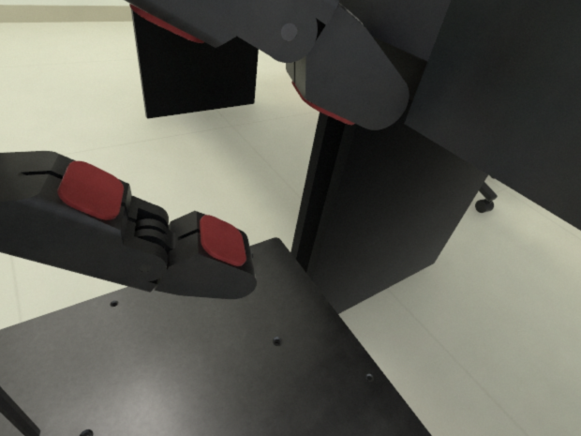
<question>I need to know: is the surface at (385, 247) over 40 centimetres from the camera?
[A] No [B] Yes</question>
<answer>[B]</answer>
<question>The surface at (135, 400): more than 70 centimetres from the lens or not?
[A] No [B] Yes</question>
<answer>[A]</answer>
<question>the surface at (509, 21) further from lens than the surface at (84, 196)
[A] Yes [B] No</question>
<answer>[B]</answer>
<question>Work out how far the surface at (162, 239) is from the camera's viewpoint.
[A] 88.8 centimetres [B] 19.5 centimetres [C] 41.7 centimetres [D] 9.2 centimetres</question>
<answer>[B]</answer>
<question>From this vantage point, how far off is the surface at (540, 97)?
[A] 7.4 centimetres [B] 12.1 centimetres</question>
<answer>[B]</answer>
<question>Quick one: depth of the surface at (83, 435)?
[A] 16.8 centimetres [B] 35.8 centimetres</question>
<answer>[B]</answer>
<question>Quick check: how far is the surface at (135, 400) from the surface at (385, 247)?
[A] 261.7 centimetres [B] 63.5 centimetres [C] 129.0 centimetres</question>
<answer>[B]</answer>
